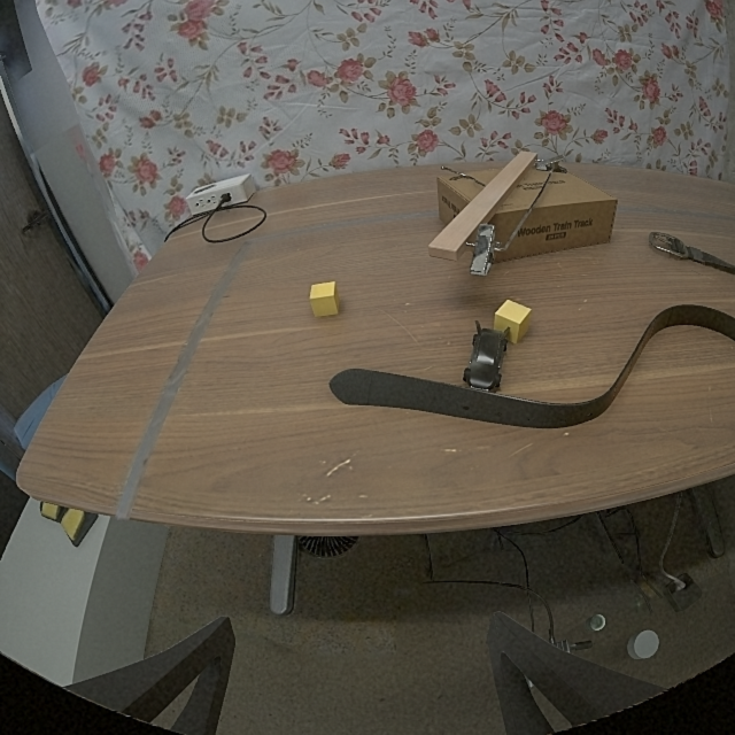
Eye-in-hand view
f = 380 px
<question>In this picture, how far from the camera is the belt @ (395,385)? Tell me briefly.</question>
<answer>Roughly 0.305 meters.</answer>
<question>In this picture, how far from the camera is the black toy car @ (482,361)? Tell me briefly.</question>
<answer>Roughly 0.308 meters.</answer>
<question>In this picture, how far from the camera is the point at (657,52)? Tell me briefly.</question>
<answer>Roughly 0.468 meters.</answer>
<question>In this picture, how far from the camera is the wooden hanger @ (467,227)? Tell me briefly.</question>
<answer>Roughly 0.337 meters.</answer>
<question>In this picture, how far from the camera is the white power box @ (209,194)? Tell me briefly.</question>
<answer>Roughly 0.706 meters.</answer>
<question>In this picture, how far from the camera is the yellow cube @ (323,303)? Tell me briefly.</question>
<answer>Roughly 0.391 meters.</answer>
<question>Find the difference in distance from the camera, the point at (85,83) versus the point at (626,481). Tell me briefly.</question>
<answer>Estimated 0.285 meters.</answer>
